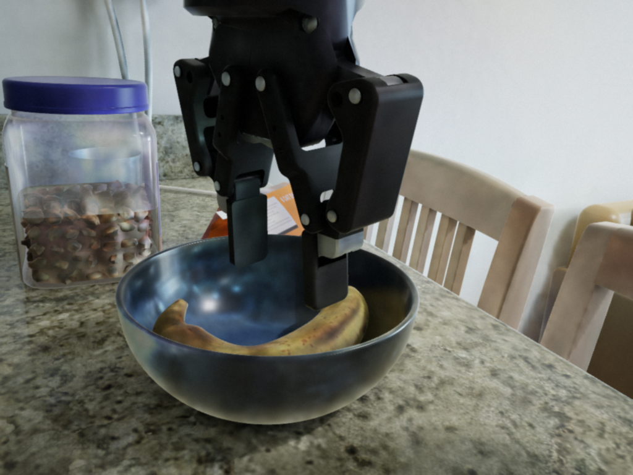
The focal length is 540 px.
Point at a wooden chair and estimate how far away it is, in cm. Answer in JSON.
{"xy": [513, 233], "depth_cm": 57.0}
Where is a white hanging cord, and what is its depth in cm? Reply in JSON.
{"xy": [148, 51], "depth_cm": 77.2}
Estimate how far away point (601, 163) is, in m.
1.366
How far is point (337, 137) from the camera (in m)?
0.232
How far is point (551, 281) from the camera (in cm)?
139.6
